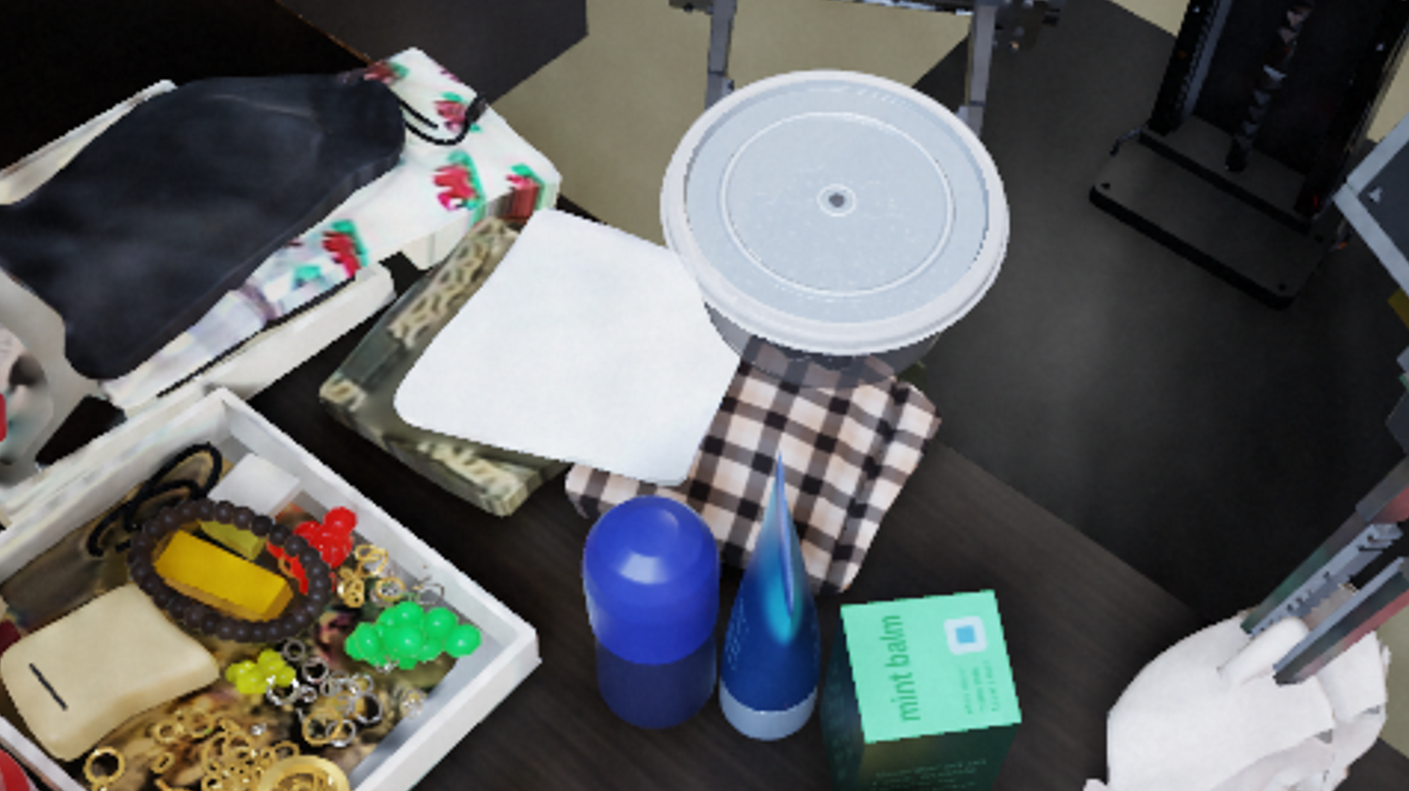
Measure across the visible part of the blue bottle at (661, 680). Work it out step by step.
Real size ≈ 4.0 cm
Edges: (598, 684), (716, 678)
Size in pixels = sqrt((716 - 598)^2 + (684 - 678)^2) = 118 px
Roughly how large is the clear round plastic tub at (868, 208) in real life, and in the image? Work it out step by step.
Real size ≈ 11.1 cm
Edges: (718, 331), (942, 106)
Size in pixels = sqrt((942 - 718)^2 + (331 - 106)^2) = 317 px
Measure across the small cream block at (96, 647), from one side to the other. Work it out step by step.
Real size ≈ 4.0 cm
Edges: (75, 610), (133, 714)
Size in pixels = sqrt((133 - 75)^2 + (714 - 610)^2) = 119 px
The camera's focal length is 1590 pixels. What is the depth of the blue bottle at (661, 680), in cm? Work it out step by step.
Depth = focal length * real size / size in pixels = 1590 * 4.0 / 118 = 53.9 cm
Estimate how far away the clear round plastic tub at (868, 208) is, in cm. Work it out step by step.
Depth = focal length * real size / size in pixels = 1590 * 11.1 / 317 = 55.7 cm
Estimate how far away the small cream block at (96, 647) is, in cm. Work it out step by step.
Depth = focal length * real size / size in pixels = 1590 * 4.0 / 119 = 53.4 cm
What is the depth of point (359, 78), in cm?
66.1
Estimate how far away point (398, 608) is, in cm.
54.2
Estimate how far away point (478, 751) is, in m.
0.54
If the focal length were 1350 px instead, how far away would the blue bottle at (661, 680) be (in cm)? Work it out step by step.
Depth = focal length * real size / size in pixels = 1350 * 4.0 / 118 = 45.8 cm
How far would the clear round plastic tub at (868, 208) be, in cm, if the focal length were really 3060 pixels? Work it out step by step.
Depth = focal length * real size / size in pixels = 3060 * 11.1 / 317 = 107.1 cm
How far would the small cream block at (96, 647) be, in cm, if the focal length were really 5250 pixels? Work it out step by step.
Depth = focal length * real size / size in pixels = 5250 * 4.0 / 119 = 176.5 cm
